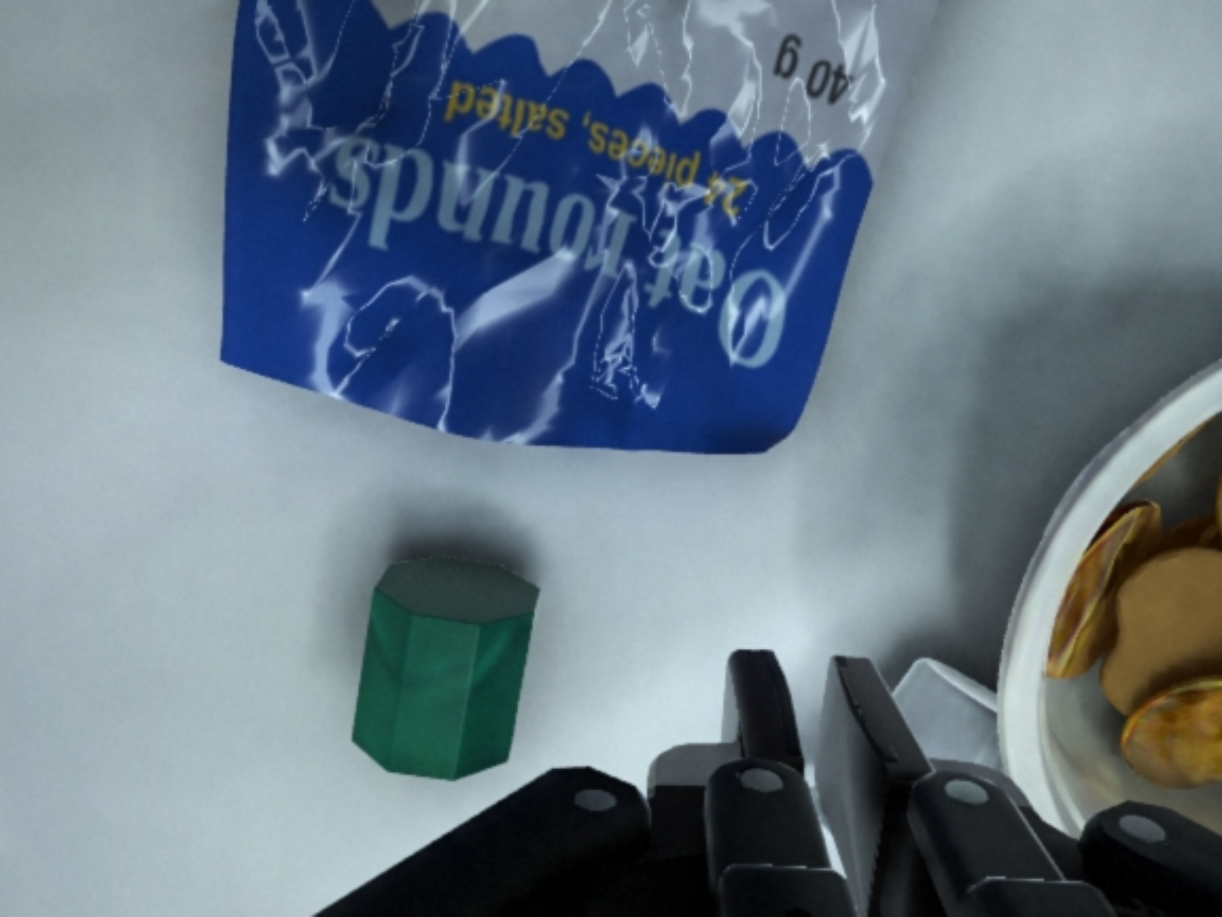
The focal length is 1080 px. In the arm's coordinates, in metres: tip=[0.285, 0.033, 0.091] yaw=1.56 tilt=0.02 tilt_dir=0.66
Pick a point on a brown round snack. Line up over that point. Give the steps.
Brown round snack: pixel (1210, 625)
Going straight down, the gripper lands at: (730, 505)
Error right in the picture ≈ 0.117 m
Error up in the picture ≈ -0.014 m
Picture right, in the arm's axes = (cos(yaw), sin(yaw)) = (cos(1.56), sin(1.56)) = (0.011, 1.000)
Picture up, in the arm's axes = (-sin(yaw), cos(yaw)) = (-1.000, 0.011)
Move = error right · picture right + error up · picture up = 0.117 · (0.011, 1.000) + (-0.014) · (-1.000, 0.011) = (0.015, 0.117) m
Target = tip + move = (0.285, 0.033) + (0.015, 0.117) = (0.300, 0.150) m
Distance to move = √(0.015² + 0.117²) = 0.118 m
Lined up before moving (within 0.02 m)? 0.118 ≥ 0.02, so no
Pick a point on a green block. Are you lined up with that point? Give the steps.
Green block: pixel (442, 618)
Going straight down, the gripper lands at: (730, 505)
Error right in the picture ≈ -0.065 m
Error up in the picture ≈ -0.020 m
Picture right, in the arm's axes = (cos(yaw), sin(yaw)) = (cos(1.56), sin(1.56)) = (0.011, 1.000)
Picture up, in the arm's axes = (-sin(yaw), cos(yaw)) = (-1.000, 0.011)
Move = error right · picture right + error up · picture up = -0.065 · (0.011, 1.000) + (-0.020) · (-1.000, 0.011) = (0.019, -0.065) m
Target = tip + move = (0.285, 0.033) + (0.019, -0.065) = (0.304, -0.032) m
Distance to move = √(0.019² + (-0.065)²) = 0.068 m
Lined up (within 0.02 m)? 0.068 ≥ 0.02, so no
